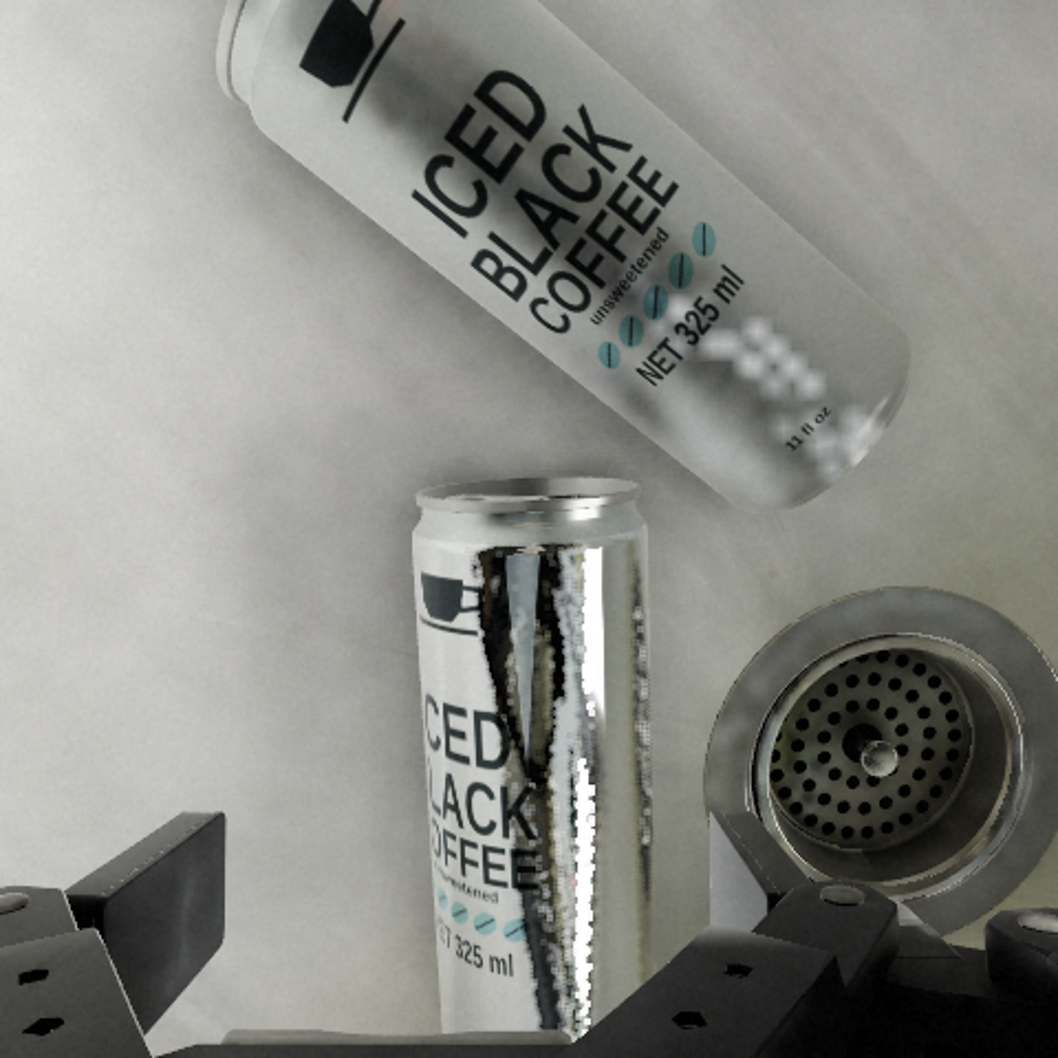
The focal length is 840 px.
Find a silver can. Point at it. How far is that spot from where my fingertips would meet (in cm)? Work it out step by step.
Where the fingertips would meet: at (476, 858), depth ≈ 14.5 cm
Silver can: at (558, 787), depth ≈ 18.7 cm
Ahead = object depth − fingertip depth = 18.7 − 14.5 = 4.2 cm
Right of the fingertips ≈ 1.5 cm
Down from the fingertips ≈ 0.1 cm
Distance = √(ahead² + right² + down²) = √(4.2² + 1.5² + 0.1²) = 4.5 cm
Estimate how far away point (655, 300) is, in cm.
17.2
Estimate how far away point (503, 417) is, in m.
0.230
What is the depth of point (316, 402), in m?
0.223
